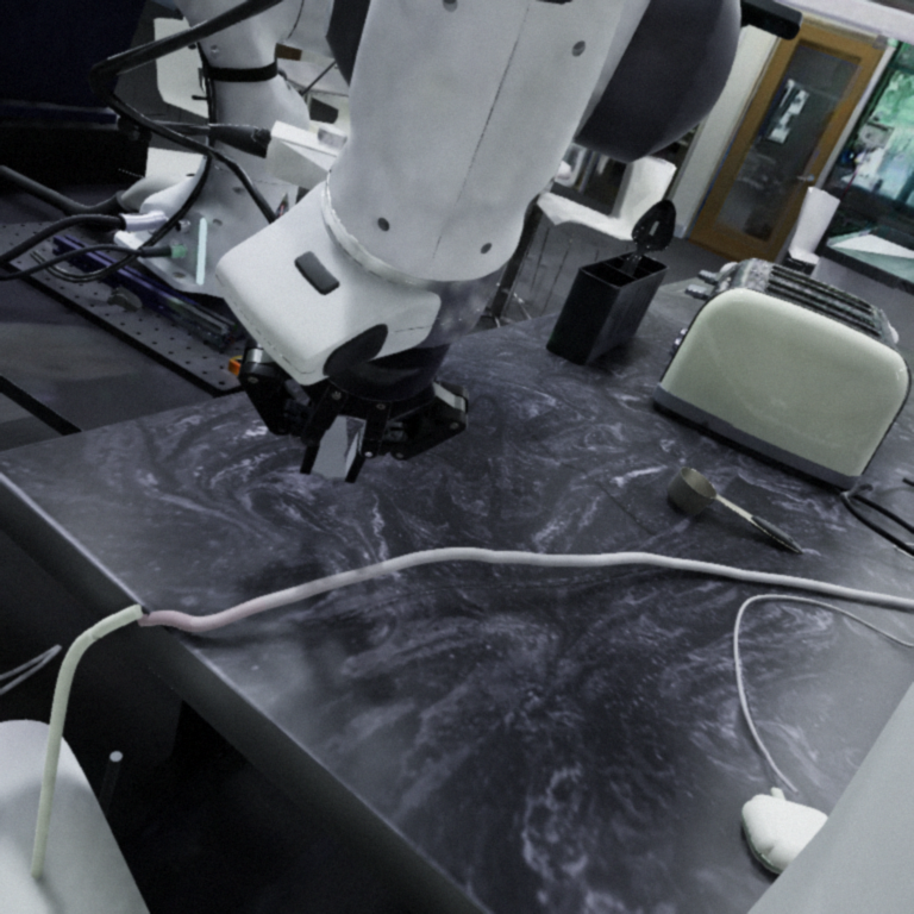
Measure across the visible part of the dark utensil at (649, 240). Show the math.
True size: about 5.3 cm
Opposite edges: (634, 224), (660, 251)
Size in pixels = sqrt((660 - 634)^2 + (251 - 224)^2) = 37 px
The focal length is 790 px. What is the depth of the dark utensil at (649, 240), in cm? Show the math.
Depth = focal length * true size / size in pixels = 790 * 5.3 / 37 = 113.2 cm
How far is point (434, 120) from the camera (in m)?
0.27
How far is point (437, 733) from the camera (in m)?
0.44
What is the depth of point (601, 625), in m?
0.57
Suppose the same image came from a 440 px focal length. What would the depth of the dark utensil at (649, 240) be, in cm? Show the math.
Depth = focal length * true size / size in pixels = 440 * 5.3 / 37 = 63.0 cm
